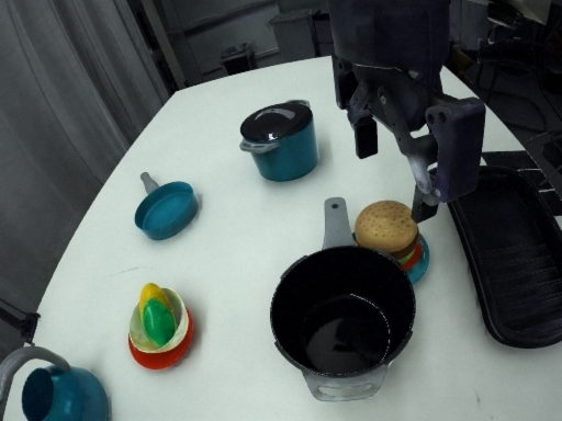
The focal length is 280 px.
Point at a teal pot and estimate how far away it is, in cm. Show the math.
Location: (277, 161)
Opposite edges: (254, 162), (317, 144)
Size in pixels = √((317 − 254)² + (162 − 144)²) = 66 px
Physical size ≈ 10.1 cm
Distance = focal length × physical size ÷ size in pixels = 280 × 10.1 ÷ 66 = 42.8 cm
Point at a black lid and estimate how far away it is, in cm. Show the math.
Location: (268, 128)
Opposite edges: (240, 131), (311, 113)
Size in pixels = √((311 − 240)² + (131 − 113)²) = 73 px
Physical size ≈ 11.1 cm
Distance = focal length × physical size ÷ size in pixels = 280 × 11.1 ÷ 73 = 42.6 cm
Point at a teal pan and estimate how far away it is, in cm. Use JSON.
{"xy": [181, 206], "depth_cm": 46.3}
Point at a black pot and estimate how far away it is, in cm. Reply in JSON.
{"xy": [372, 315], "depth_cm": 26.8}
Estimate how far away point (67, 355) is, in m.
0.303
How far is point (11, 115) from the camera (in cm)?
46.5
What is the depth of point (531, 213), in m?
0.280
